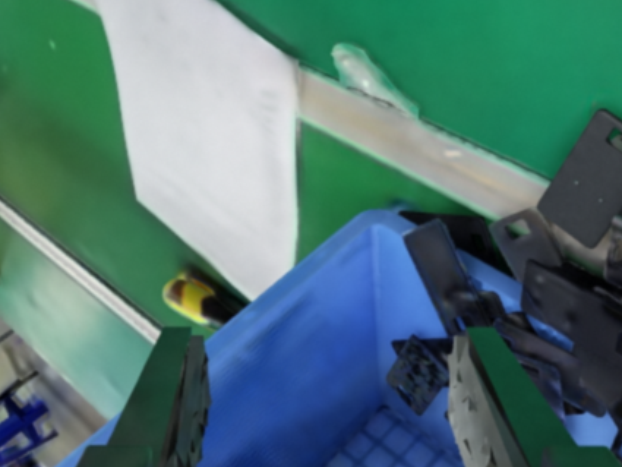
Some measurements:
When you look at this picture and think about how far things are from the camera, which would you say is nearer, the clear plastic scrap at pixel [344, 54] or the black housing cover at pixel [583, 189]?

The black housing cover.

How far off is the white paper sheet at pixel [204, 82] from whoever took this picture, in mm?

593 mm.

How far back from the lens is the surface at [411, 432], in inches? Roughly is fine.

23 in.

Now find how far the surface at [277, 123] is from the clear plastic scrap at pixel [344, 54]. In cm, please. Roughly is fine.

9 cm.

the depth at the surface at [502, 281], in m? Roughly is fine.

0.45 m.

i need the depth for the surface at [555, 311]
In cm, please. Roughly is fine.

42 cm.

